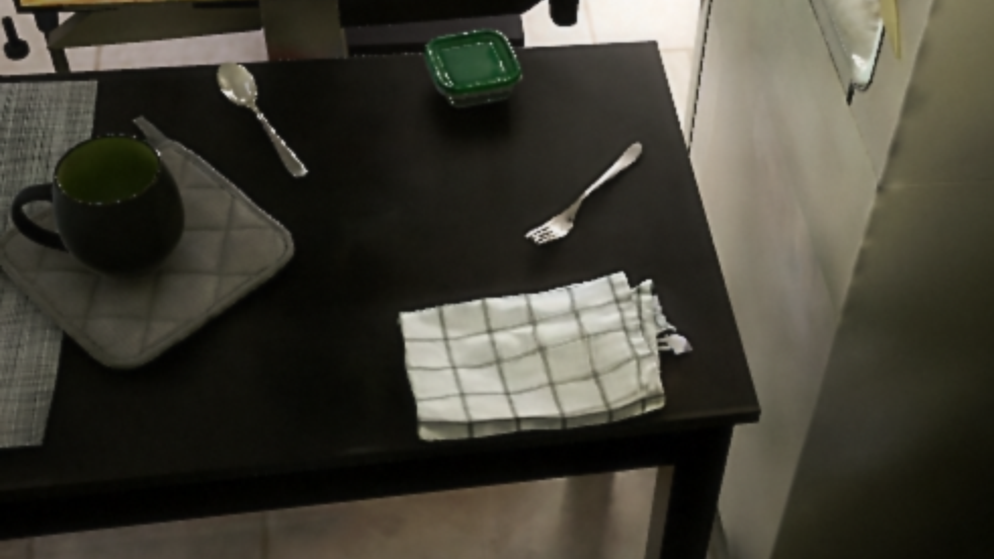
**Question:** Give me a length estimate for the white checked towel at pixel (482, 355).
**Answer:** ~0.24m.

**Question:** Jaw opening for the black mug at pixel (100, 177)?
**Answer:** ~0.12m.

**Question:** Depth comparison between the white checked towel at pixel (482, 355) and the silver utensil at pixel (241, 88): which is farther?
**Answer:** The silver utensil.

